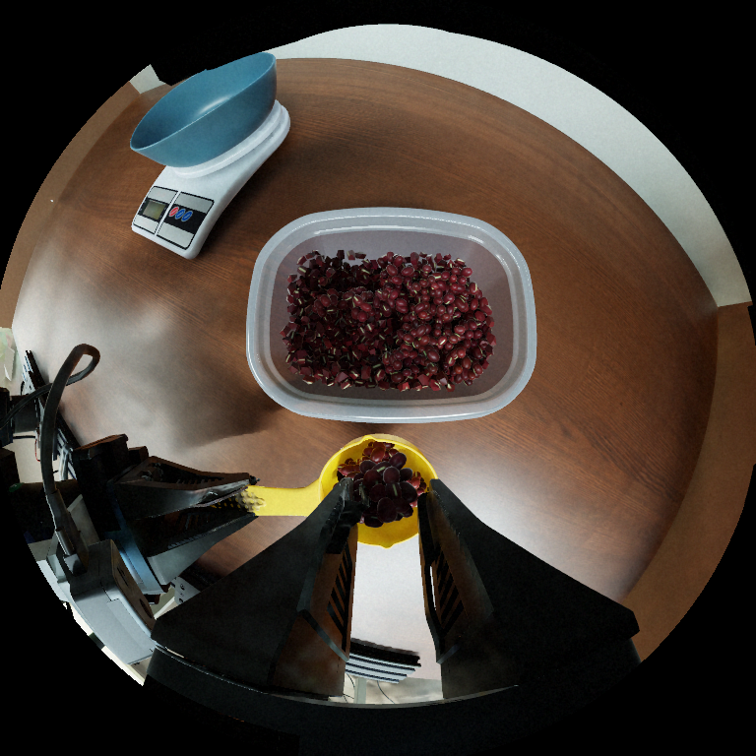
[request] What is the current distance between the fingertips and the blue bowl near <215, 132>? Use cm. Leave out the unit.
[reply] 29.1
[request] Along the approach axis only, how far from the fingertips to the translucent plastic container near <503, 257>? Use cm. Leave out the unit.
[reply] 8.6
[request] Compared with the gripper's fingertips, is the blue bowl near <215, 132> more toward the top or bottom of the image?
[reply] top
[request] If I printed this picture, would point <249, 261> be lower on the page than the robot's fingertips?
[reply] no
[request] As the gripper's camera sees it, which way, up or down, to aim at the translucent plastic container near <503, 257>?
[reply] up
